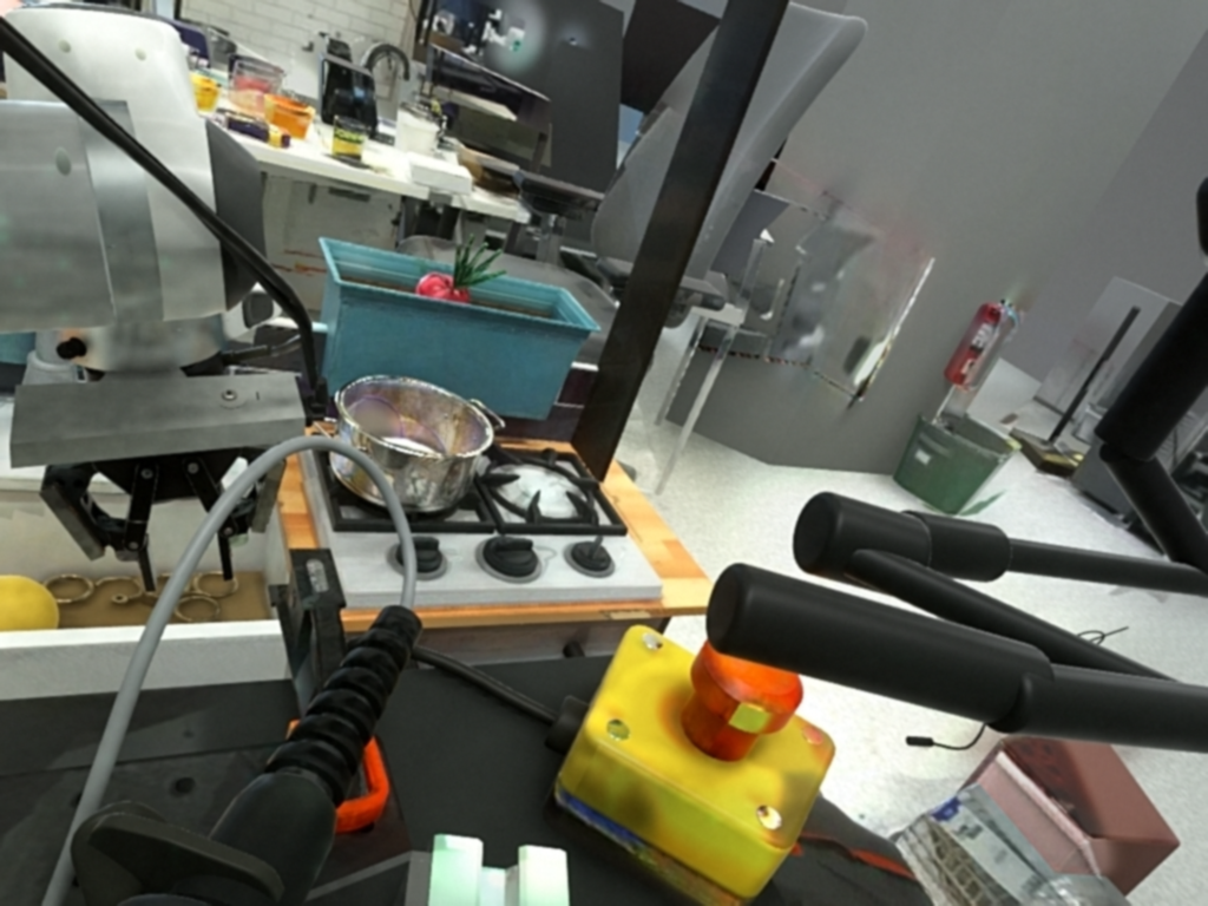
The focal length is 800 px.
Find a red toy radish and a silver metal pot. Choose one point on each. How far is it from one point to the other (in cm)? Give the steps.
Red toy radish: pixel (442, 284), depth ≈ 75.5 cm
Silver metal pot: pixel (420, 420), depth ≈ 72.8 cm
Difference in the image plane ≈ 13.1 cm
Depth difference = 75.5 - 72.8 = 2.7 cm
Straight-line distance = √(difference in the image plane² + depth difference²) = √(13.1² + 2.7²) = 13.4 cm
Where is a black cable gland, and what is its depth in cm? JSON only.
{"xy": [341, 720], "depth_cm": 21.9}
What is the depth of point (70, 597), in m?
0.626
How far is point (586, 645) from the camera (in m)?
0.730
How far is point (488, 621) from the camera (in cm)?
63.6
